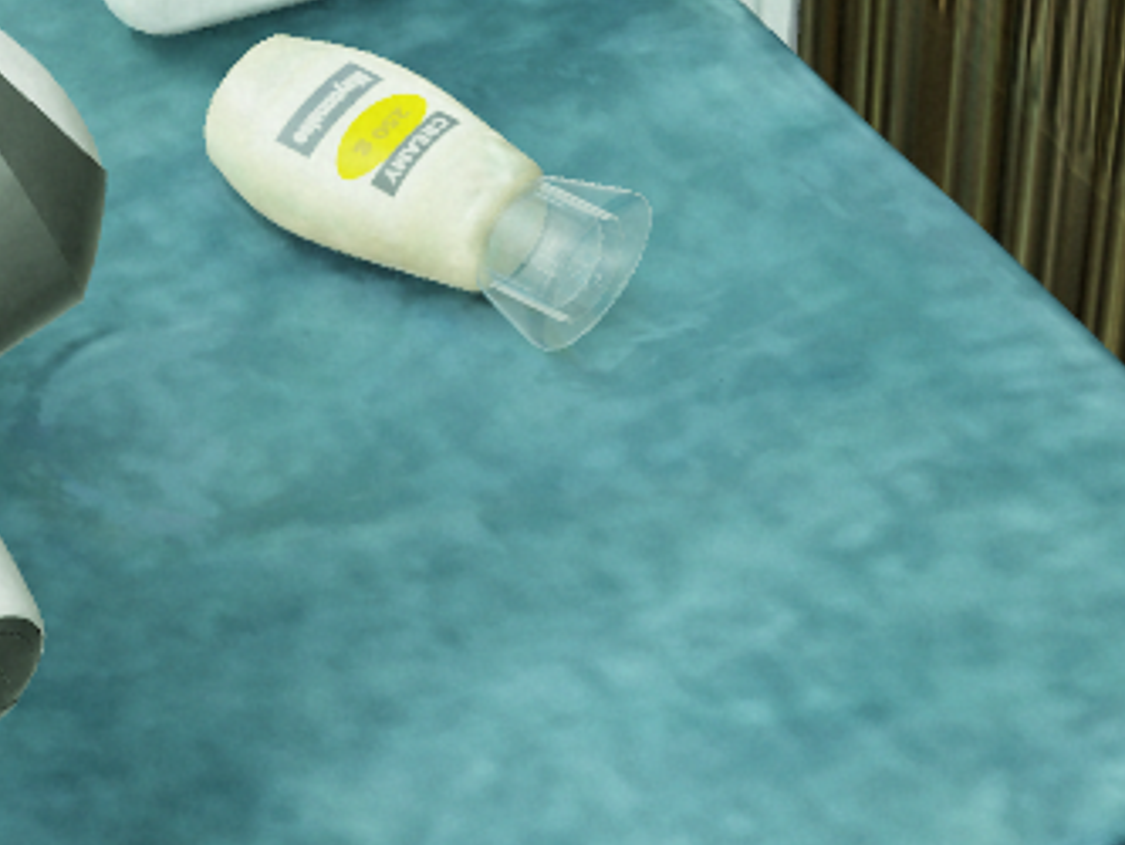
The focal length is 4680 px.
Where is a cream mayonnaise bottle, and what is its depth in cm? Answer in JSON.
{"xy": [363, 167], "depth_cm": 163.3}
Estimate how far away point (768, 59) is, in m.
1.732
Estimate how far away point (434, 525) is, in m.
1.579
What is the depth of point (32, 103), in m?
1.204
